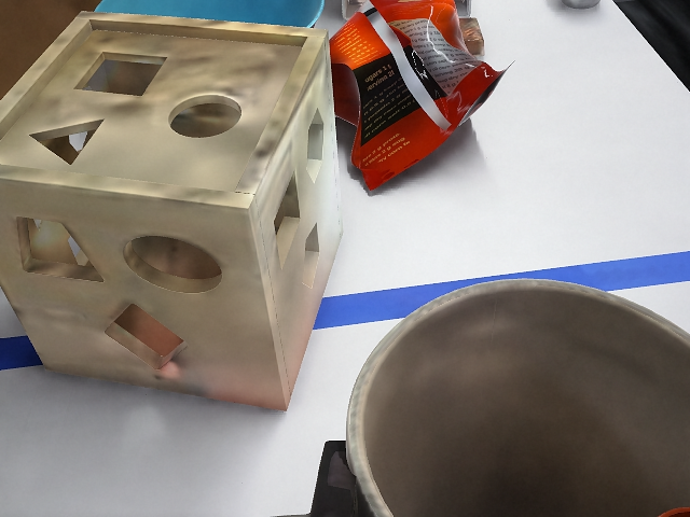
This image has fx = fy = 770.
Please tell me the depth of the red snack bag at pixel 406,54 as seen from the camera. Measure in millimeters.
524 mm
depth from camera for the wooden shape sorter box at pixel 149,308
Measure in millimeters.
365 mm
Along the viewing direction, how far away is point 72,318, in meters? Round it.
0.39 m
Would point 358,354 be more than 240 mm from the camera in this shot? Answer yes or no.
Yes
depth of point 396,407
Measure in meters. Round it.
0.17 m
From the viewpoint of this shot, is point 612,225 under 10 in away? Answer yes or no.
No
